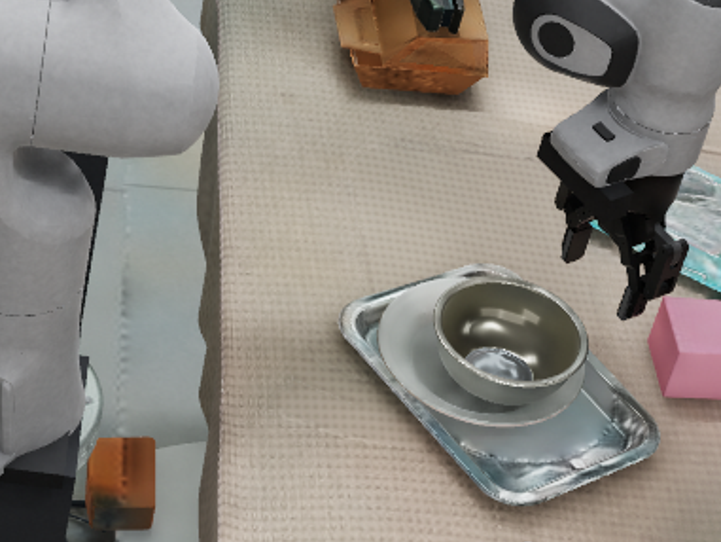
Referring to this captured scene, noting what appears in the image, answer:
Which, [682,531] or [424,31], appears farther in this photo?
[424,31]

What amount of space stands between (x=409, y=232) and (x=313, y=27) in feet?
1.011

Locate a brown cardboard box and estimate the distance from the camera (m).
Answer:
(392, 29), 2.487 m

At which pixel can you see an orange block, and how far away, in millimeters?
(114,465), 2988 millimeters

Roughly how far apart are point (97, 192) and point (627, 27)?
0.687m

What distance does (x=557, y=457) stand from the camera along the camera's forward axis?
2.149m

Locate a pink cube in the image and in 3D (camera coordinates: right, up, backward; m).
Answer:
(689,364), at (0.286, -0.082, -2.211)

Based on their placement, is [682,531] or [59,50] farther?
[682,531]

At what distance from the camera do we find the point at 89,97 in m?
1.808

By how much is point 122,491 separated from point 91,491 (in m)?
0.035

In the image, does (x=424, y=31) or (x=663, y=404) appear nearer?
(x=663, y=404)

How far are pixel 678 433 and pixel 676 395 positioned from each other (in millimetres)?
43

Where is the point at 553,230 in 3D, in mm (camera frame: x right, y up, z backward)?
(181, 38, -2380)

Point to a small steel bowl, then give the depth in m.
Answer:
[498,338], 2.235 m

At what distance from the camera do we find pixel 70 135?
1827 millimetres

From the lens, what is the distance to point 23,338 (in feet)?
6.423

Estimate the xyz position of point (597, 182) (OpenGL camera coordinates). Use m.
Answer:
(0.190, 0.071, -2.040)

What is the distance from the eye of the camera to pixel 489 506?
2095 mm

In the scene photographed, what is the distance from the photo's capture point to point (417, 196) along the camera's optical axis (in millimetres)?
2379

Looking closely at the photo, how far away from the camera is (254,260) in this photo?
226.7 centimetres

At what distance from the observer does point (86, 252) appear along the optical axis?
1949 mm
